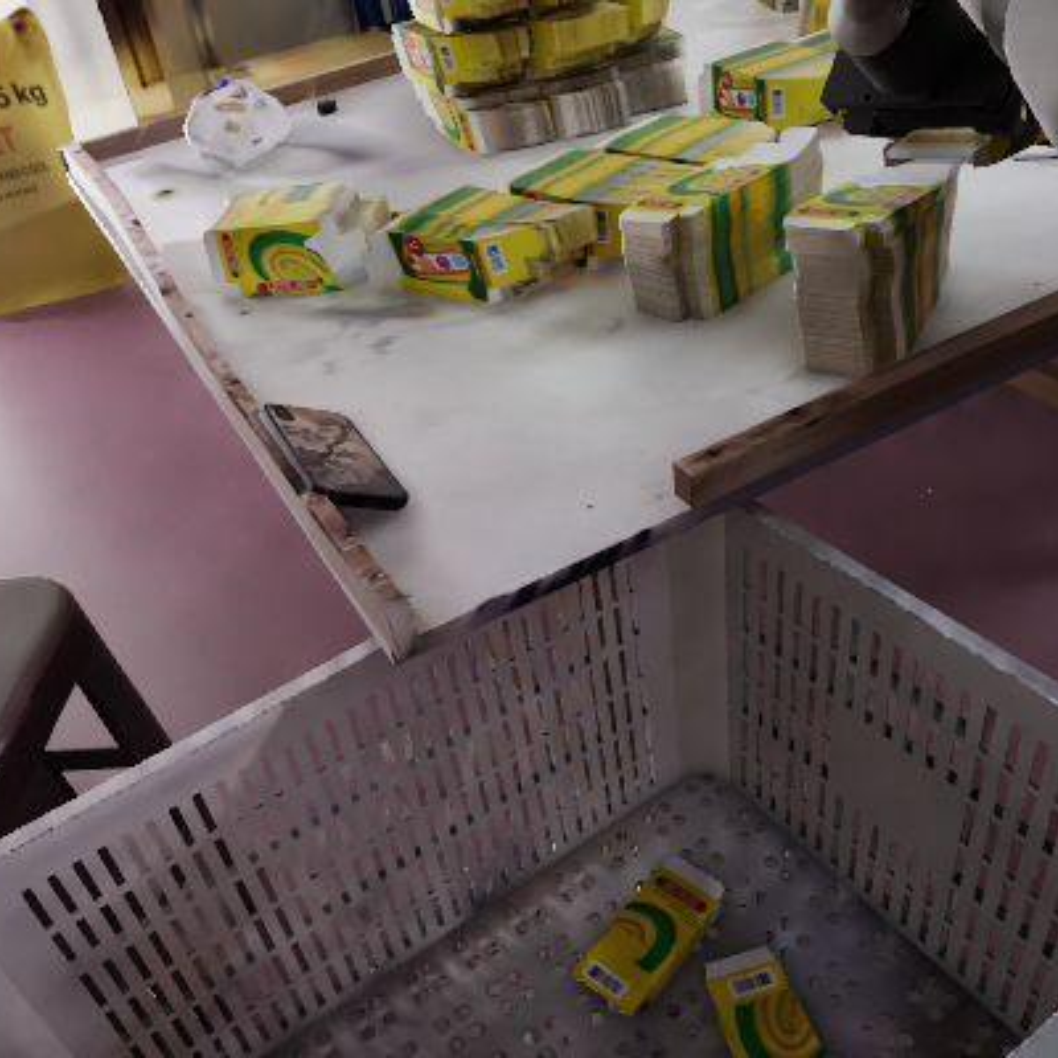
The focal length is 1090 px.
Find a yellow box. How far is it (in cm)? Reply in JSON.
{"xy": [609, 961], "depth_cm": 81.5}
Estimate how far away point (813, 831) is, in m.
0.86
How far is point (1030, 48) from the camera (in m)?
0.31
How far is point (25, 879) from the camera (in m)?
0.63
